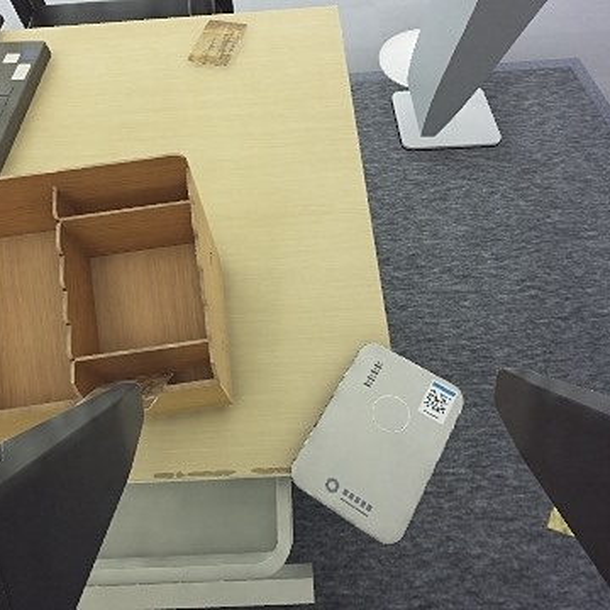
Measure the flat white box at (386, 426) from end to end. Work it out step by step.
Real span ≈ 12.2 cm
Opposite edges: (339, 514), (420, 367)
Apparent span = √((420 − 339)² + (514 − 367)²) = 168 px
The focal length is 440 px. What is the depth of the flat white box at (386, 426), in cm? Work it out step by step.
Depth = focal length × real span / apparent span = 440 × 12.2 / 168 = 32.0 cm
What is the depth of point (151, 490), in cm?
45.3
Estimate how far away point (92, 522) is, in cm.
8.1
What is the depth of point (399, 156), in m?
1.40
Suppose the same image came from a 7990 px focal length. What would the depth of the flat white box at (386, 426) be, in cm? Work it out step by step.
Depth = focal length × real span / apparent span = 7990 × 12.2 / 168 = 580.2 cm
